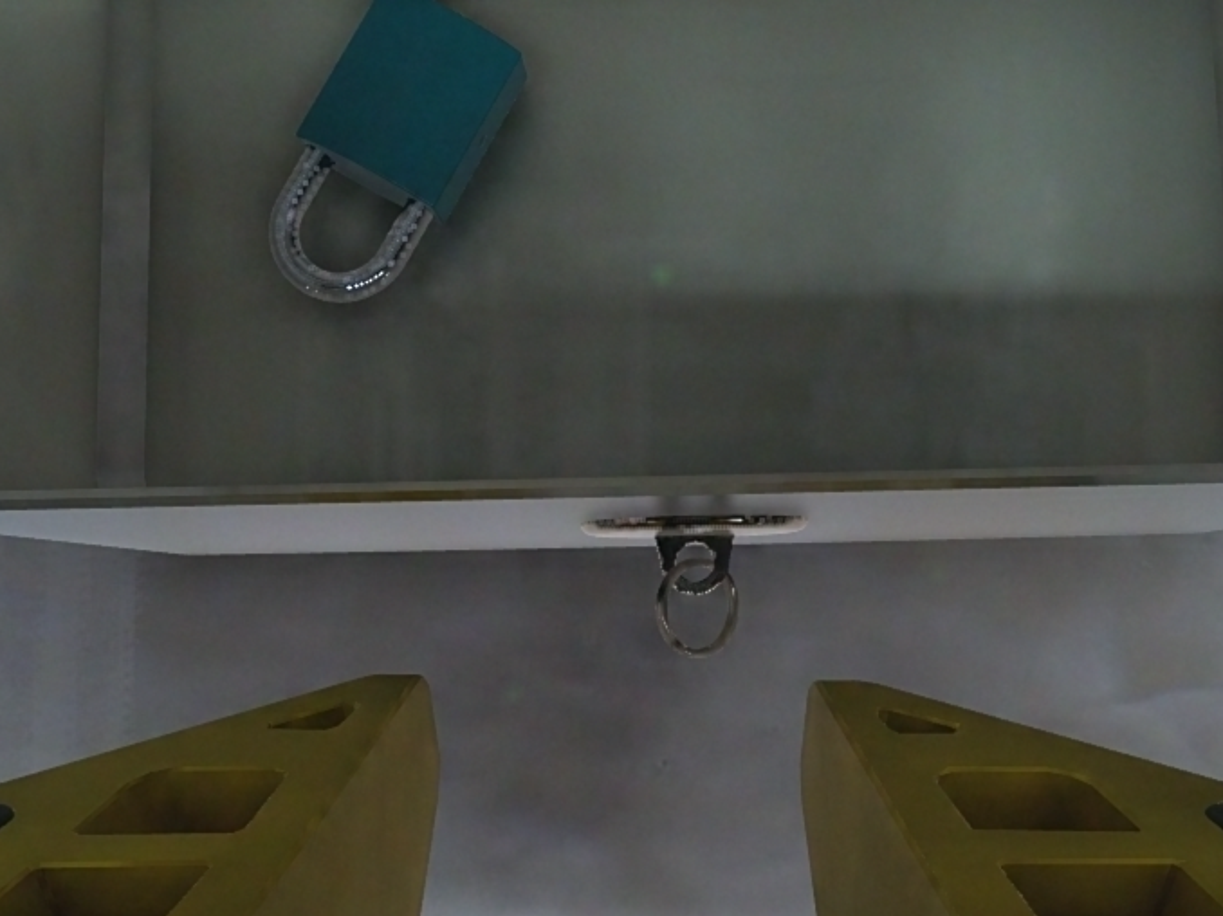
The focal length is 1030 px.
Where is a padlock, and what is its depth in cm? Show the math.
Pixel: (424, 130)
Edges: (304, 292), (463, 15)
Span in pixels = sqrt((463 - 304)**2 + (292 - 15)**2) = 319 px
Real span ~ 4.4 cm
Depth = focal length * real span / span in pixels = 1030 * 4.4 / 319 = 14.2 cm
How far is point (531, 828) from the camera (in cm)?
14.8
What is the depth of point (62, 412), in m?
0.14
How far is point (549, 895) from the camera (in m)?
0.15
